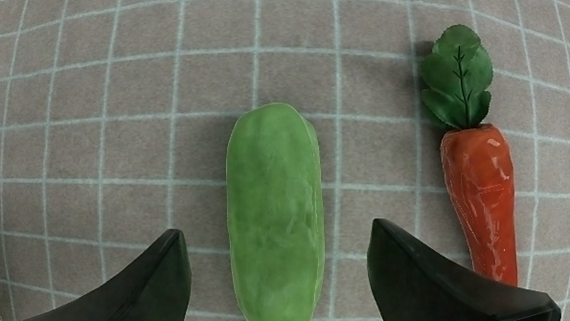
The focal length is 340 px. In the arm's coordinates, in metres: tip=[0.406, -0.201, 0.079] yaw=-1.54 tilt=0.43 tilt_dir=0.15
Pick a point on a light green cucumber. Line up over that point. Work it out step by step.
Light green cucumber: at (289, 230)
Spot straight below the gripper: (279, 236)
Gap right in the picture ~ 0.005 m
Gap up in the picture ~ 0.003 m
Picture right, in the arm's axes = (cos(yaw), sin(yaw)) = (cos(-1.54), sin(-1.54)) = (0.031, -1.000)
Picture up, in the arm's axes = (-sin(yaw), cos(yaw)) = (1.000, 0.031)
Move = gap right * picture right + gap up * picture up = 0.005 * (0.031, -1.000) + 0.003 * (1.000, 0.031) = (0.003, -0.005) m
Goal = tip + move = (0.406, -0.201) + (0.003, -0.005) = (0.409, -0.206) m
Distance to move = sqrt(0.003**2 + (-0.005)**2) = 0.006 m
Already lined up (within 0.02 m)? 0.006 < 0.02, so yes
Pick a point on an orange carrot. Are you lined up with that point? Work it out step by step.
Orange carrot: at (480, 202)
Spot straight below the gripper: (279, 236)
Gap right in the picture ~ 0.104 m
Gap up in the picture ~ 0.009 m
Picture right, in the arm's axes = (cos(yaw), sin(yaw)) = (cos(-1.54), sin(-1.54)) = (0.031, -1.000)
Picture up, in the arm's axes = (-sin(yaw), cos(yaw)) = (1.000, 0.031)
Move = gap right * picture right + gap up * picture up = 0.104 * (0.031, -1.000) + 0.009 * (1.000, 0.031) = (0.012, -0.104) m
Goal = tip + move = (0.406, -0.201) + (0.012, -0.104) = (0.418, -0.305) m
Distance to move = sqrt(0.012**2 + (-0.104)**2) = 0.105 m
Lined up (within 0.02 m)? 0.105 >= 0.02, so no
